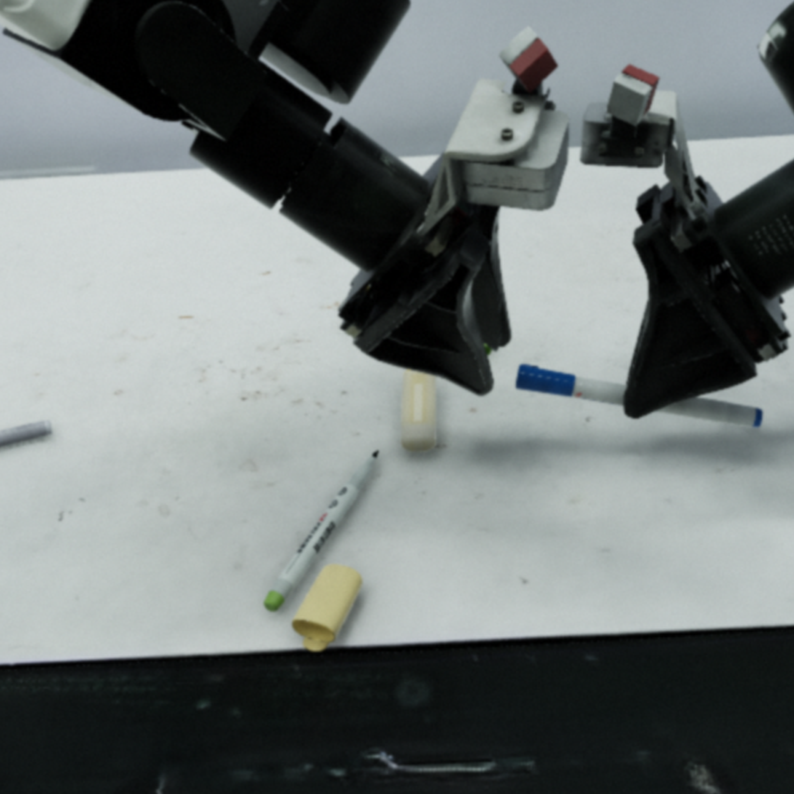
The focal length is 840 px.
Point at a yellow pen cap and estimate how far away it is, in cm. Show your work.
Location: (318, 620)
Edges: (305, 646), (345, 565)
Apparent size = sqrt((345 - 305)**2 + (646 - 565)**2) = 90 px
True size ~ 4.6 cm
Depth = focal length * true size / apparent size = 840 * 4.6 / 90 = 42.9 cm
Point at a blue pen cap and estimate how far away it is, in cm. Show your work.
Location: (531, 381)
Edges: (517, 376), (573, 385)
Apparent size = sqrt((573 - 517)**2 + (385 - 376)**2) = 57 px
True size ~ 3.4 cm
Depth = focal length * true size / apparent size = 840 * 3.4 / 57 = 50.1 cm
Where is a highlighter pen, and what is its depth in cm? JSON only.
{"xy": [414, 381], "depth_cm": 58.2}
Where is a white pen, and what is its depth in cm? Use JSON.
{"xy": [285, 587], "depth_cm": 44.2}
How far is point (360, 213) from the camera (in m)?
0.41
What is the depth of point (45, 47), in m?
0.32
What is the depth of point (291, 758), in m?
0.37
